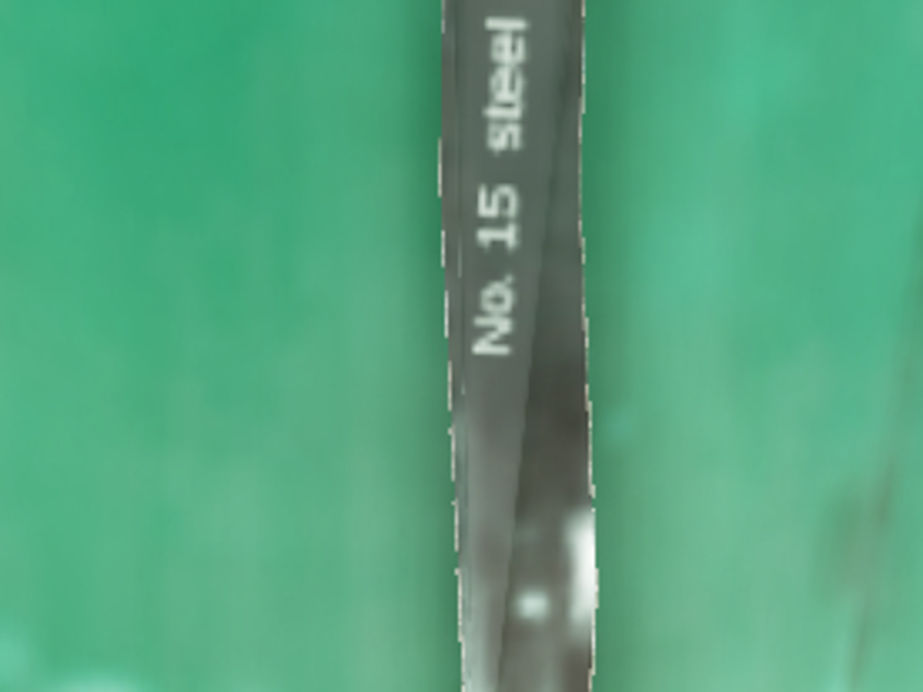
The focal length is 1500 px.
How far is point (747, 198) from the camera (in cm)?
12.3
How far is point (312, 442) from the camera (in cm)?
13.0
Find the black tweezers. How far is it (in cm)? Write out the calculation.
Location: (496, 85)
Edges: (448, 338), (585, 337)
Span in pixels = √((585 - 448)² + (338 - 337)²) = 137 px
Real span ≈ 1.1 cm
Distance from the camera = focal length · real span / span in pixels = 1500 · 1.1 / 137 = 12.0 cm
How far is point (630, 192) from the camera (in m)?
0.12
